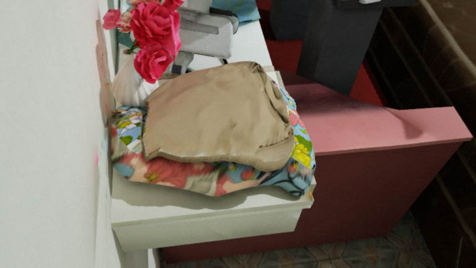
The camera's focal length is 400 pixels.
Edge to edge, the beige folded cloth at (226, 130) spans 24.5 centimeters.
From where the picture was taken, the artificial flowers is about 61.0 centimeters away.
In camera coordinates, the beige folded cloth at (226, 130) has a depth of 62.9 centimeters.
